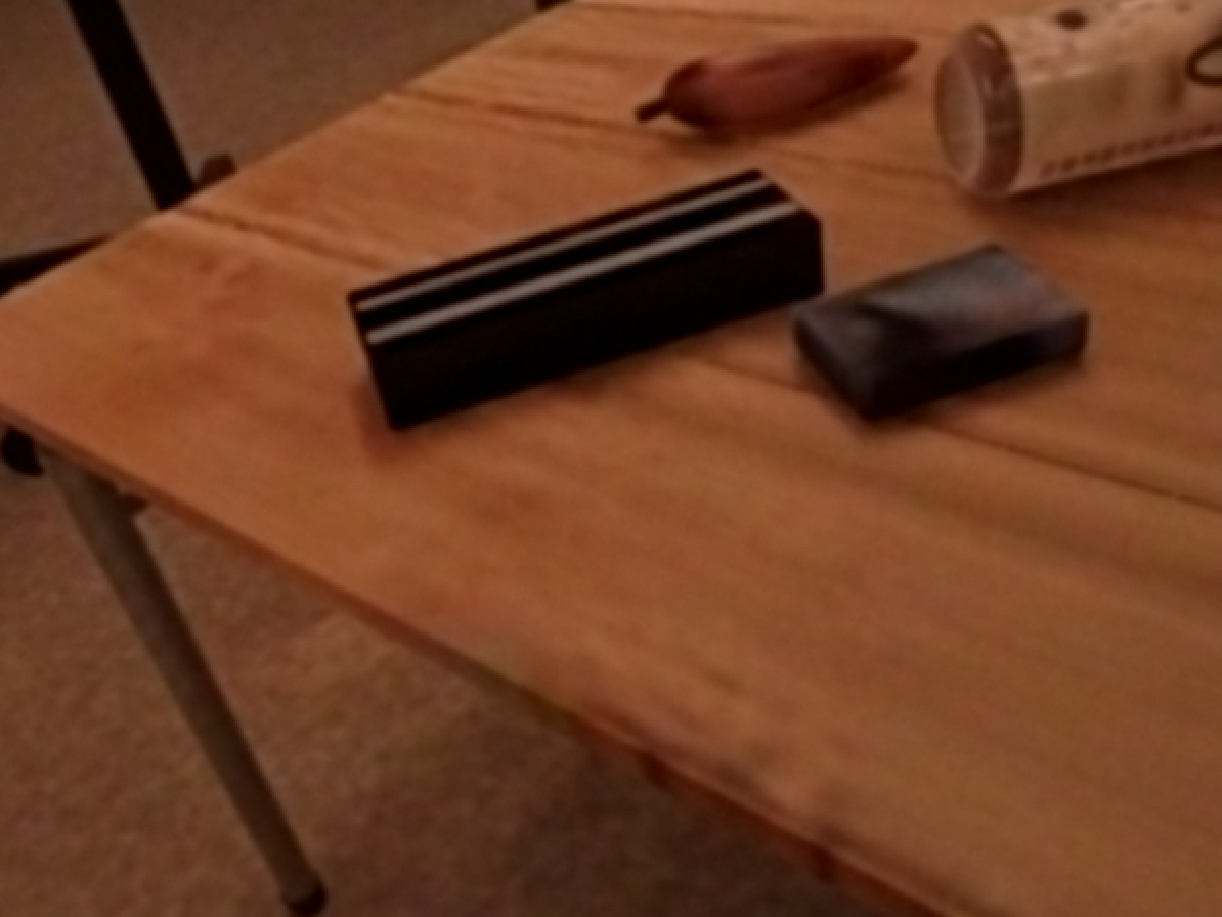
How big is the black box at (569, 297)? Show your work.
Real span: about 16.4 cm
Endpoints: (368, 363), (816, 217)
Apparent span = sqrt((816 - 368)^2 + (363 - 217)^2) = 471 px
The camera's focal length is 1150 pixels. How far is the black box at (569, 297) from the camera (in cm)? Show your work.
Distance from the camera = focal length * real span / apparent span = 1150 * 16.4 / 471 = 40.0 cm
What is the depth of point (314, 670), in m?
0.958
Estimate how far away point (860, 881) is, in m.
0.243
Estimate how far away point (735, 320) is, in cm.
41.6
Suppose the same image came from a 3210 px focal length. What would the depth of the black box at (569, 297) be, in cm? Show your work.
Distance from the camera = focal length * real span / apparent span = 3210 * 16.4 / 471 = 111.8 cm
